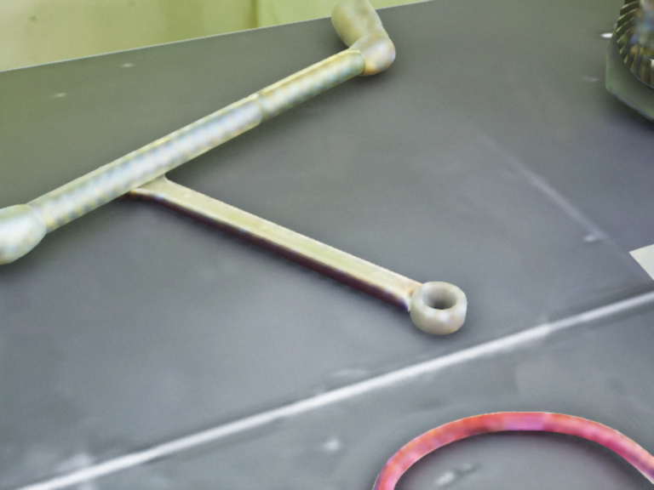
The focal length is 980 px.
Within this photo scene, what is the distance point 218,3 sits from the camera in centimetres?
130.2

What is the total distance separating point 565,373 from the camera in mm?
232

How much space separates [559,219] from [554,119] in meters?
0.06

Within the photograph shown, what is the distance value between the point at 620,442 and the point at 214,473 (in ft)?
0.28

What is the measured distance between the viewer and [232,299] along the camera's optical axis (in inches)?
9.99

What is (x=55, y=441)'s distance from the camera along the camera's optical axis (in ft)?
0.70

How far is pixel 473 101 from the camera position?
0.34 metres

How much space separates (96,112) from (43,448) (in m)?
0.15

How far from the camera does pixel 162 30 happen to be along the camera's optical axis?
1294 millimetres

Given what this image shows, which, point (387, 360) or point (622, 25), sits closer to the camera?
point (387, 360)

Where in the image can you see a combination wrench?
(211, 216)

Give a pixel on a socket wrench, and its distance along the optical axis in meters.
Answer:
(76, 198), 0.269 meters

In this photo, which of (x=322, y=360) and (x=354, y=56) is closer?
(x=322, y=360)

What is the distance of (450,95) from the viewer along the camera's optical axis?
13.63 inches

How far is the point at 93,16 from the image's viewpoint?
4.098 feet

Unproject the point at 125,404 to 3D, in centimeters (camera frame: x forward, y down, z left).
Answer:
(22.3, 3.6, 4.6)

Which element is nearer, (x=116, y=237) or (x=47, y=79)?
(x=116, y=237)

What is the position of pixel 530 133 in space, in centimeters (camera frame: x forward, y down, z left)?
(32.5, -3.7, -6.8)

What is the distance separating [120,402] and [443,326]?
7.9 centimetres
